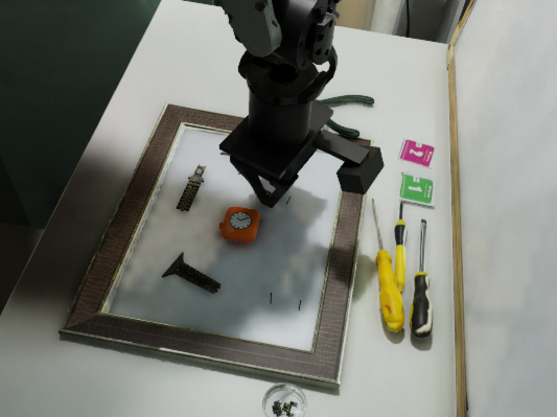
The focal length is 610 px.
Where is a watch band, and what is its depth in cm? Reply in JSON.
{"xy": [188, 270], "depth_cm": 59.5}
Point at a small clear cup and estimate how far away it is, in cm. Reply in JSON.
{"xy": [279, 390], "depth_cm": 53.3}
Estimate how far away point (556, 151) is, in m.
0.468
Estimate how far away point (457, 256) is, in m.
0.628
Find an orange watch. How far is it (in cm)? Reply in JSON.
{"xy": [245, 226], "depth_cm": 62.1}
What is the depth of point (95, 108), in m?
1.141
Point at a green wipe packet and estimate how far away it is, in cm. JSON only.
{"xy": [422, 187], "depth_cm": 69.7}
